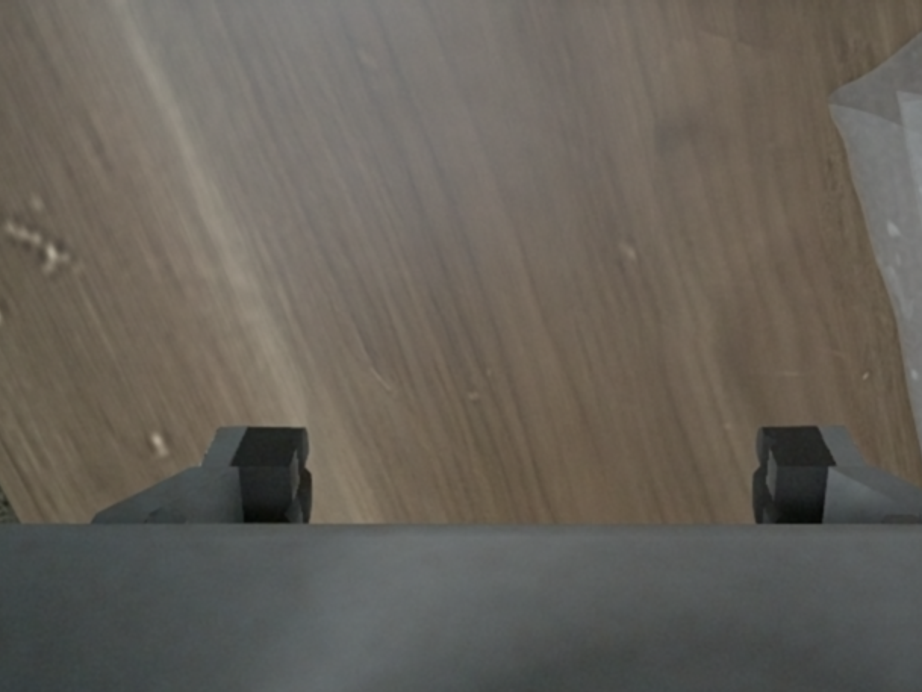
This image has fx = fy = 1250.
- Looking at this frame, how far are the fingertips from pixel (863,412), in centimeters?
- 25.0 centimeters
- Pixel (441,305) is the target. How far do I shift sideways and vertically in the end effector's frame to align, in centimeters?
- 2.9 centimeters to the left, then 4.9 centimeters down
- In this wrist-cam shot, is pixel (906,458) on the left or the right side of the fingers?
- Right
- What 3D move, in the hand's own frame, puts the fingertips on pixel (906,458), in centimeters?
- 13.6 centimeters to the right, then 10.8 centimeters down, then 20.2 centimeters forward
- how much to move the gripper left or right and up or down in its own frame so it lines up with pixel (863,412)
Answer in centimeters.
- 11.9 centimeters to the right, then 9.0 centimeters down
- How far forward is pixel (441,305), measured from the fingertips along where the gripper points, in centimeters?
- 19.9 centimeters
